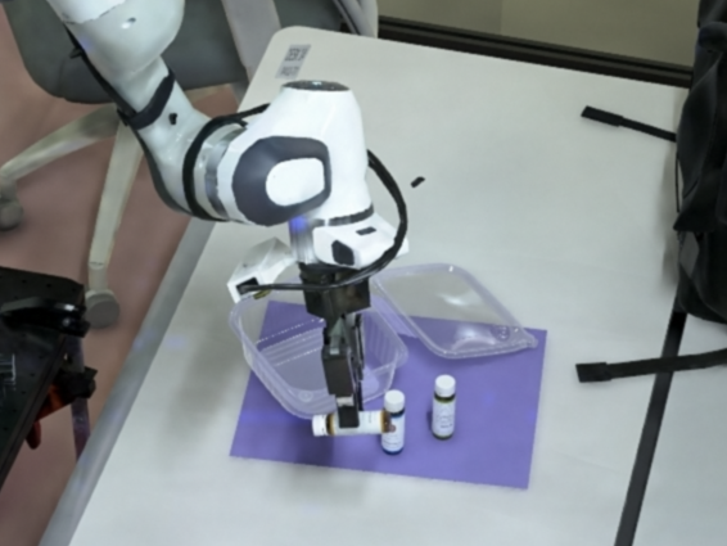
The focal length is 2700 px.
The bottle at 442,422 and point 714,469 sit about 30 cm from each other.
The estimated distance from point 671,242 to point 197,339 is 59 cm.
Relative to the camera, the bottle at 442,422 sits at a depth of 295 cm.
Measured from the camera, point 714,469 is 294 cm away.
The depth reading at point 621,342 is 310 cm.
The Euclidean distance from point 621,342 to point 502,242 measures 22 cm.
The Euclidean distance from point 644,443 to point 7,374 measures 74 cm.
